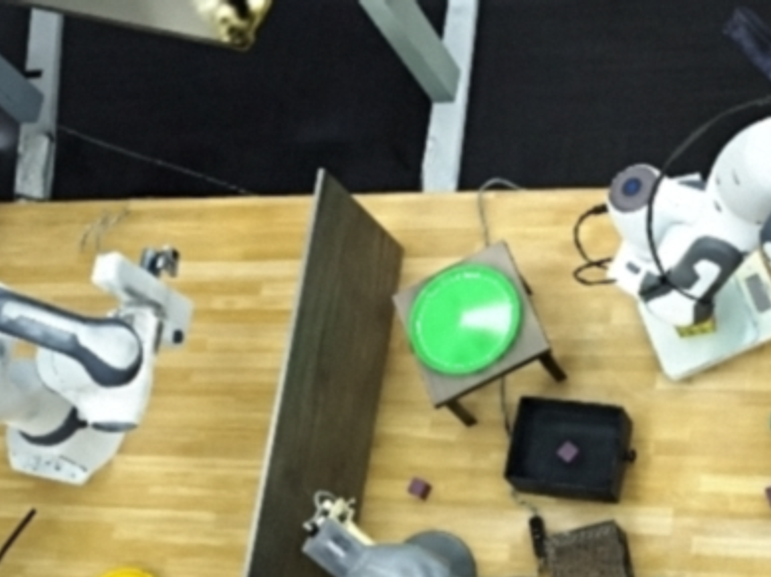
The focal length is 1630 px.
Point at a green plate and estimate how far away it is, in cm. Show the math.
Pixel: (464, 310)
Endpoints: (410, 319), (519, 319)
Apparent size = 519 - 410 = 109 px
Physical size ≈ 17.3 cm
Distance from the camera = focal length · physical size / apparent size = 1630 · 17.3 / 109 = 258.7 cm
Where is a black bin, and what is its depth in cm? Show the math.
Pixel: (591, 480)
Endpoints: (509, 443), (635, 457)
Apparent size = √((635 - 509)² + (457 - 443)²) = 127 px
Physical size ≈ 19.2 cm
Distance from the camera = focal length · physical size / apparent size = 1630 · 19.2 / 127 = 246.4 cm
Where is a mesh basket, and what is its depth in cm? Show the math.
Pixel: (577, 576)
Endpoints: (551, 575), (630, 555)
Apparent size = √((630 - 551)² + (575 - 555)²) = 81 px
Physical size ≈ 12.1 cm
Distance from the camera = focal length · physical size / apparent size = 1630 · 12.1 / 81 = 243.5 cm
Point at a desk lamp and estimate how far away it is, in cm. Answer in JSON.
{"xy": [373, 574], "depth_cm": 200.4}
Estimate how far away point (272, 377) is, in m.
2.714
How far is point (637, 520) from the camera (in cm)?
241.8
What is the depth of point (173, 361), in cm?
279.2
